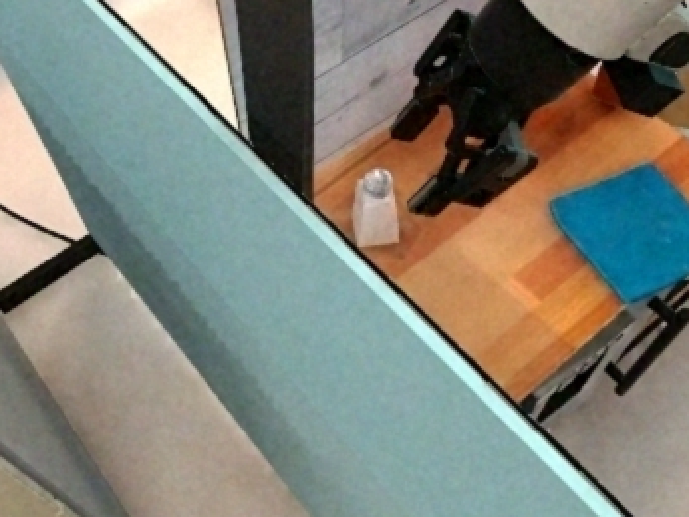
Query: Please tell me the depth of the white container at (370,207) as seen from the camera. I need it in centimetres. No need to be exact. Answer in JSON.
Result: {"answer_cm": 59}
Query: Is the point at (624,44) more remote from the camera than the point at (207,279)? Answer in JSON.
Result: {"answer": false}
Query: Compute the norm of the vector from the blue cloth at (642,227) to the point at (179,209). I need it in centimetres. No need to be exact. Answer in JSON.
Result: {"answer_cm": 38}
